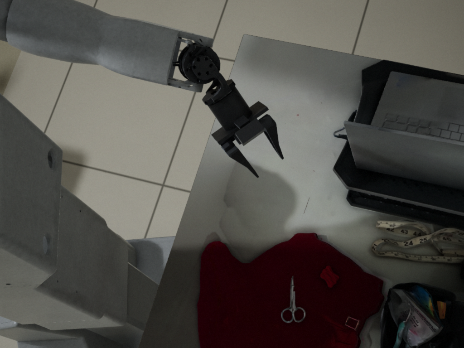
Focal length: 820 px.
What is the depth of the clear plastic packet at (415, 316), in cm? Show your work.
Actual size ≈ 9.9 cm
Edge pixels: (405, 290), (425, 342)
Apparent size = √((425 − 405)² + (342 − 290)²) = 56 px
Distance from the camera = focal length × actual size ÷ apparent size = 820 × 9.9 ÷ 56 = 145.0 cm
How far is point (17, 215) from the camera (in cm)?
99.5
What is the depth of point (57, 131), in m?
2.64
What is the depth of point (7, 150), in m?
0.98
